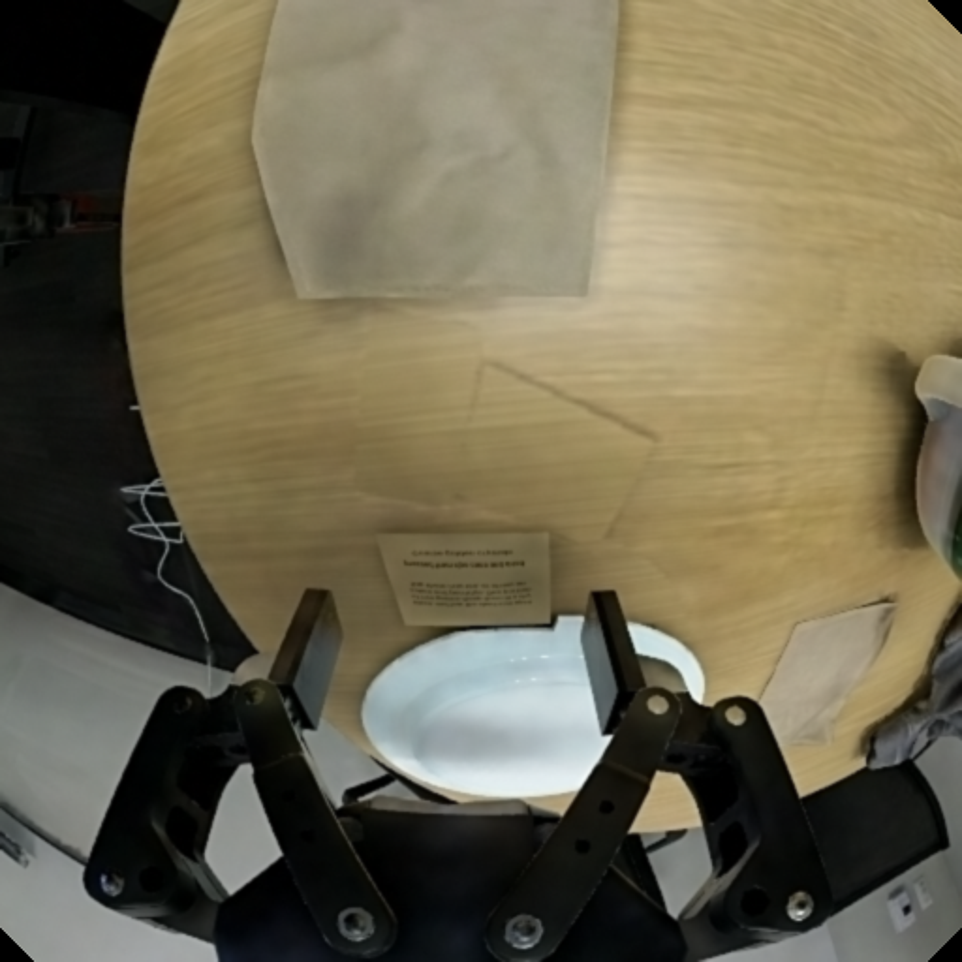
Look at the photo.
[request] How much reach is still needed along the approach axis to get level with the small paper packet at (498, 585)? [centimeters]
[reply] 2.2 centimeters
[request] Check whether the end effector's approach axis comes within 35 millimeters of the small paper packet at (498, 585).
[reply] yes
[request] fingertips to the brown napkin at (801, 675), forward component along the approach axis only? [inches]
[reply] 0.9 inches
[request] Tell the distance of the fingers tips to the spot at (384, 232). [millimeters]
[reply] 113 millimeters
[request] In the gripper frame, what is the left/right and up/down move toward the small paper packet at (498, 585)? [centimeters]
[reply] 1.3 centimeters right, 1.5 centimeters down
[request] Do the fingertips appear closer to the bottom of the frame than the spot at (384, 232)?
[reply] yes
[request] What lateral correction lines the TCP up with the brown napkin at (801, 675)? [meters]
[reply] 0.202 meters right
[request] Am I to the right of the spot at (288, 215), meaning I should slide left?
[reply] yes
